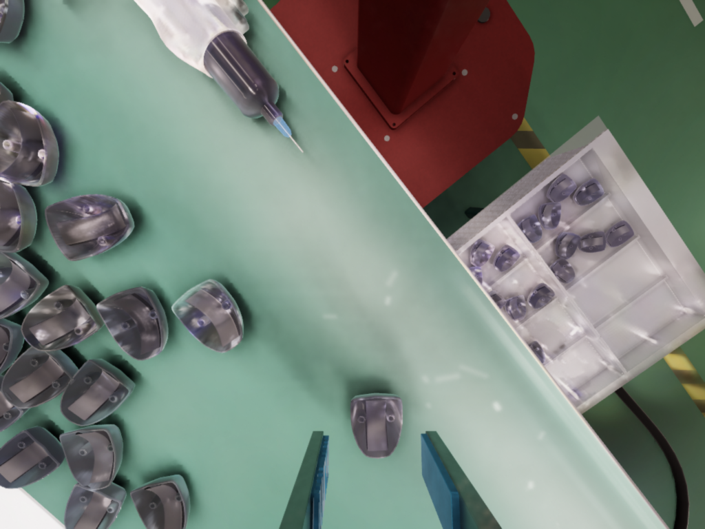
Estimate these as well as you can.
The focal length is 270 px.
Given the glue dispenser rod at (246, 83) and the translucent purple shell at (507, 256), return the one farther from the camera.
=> The translucent purple shell
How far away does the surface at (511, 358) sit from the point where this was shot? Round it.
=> Approx. 19 cm
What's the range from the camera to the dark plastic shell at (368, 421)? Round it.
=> Approx. 19 cm
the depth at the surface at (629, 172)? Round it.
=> Approx. 43 cm
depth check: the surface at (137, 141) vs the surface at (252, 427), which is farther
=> The surface at (252, 427)
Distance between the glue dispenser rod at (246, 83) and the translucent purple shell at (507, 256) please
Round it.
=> Approx. 47 cm
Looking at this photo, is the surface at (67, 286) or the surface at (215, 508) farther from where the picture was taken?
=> The surface at (215, 508)
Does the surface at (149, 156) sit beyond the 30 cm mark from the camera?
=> No
